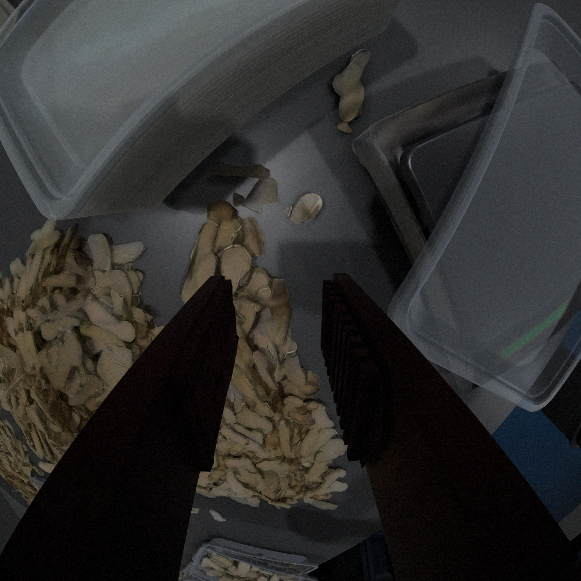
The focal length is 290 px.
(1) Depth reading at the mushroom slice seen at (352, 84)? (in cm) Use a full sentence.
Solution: The distance between the camera and the mushroom slice seen at (352, 84) comes out to 18.2 centimeters.
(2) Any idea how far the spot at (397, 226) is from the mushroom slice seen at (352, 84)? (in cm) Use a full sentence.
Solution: distance from the spot at (397, 226) to the mushroom slice seen at (352, 84) is roughly 11.8 centimeters
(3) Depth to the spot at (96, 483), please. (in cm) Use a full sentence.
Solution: By my estimate, the spot at (96, 483) is 1.7 centimeters from the camera.
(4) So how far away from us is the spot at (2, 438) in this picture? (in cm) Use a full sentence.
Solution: The range from the camera to the spot at (2, 438) is 34.9 centimeters.
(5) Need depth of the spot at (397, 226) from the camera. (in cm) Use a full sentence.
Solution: The spot at (397, 226) sits 19.2 centimeters from the camera.
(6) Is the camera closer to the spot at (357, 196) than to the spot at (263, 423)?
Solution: yes
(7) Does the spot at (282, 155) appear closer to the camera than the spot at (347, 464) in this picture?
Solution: yes
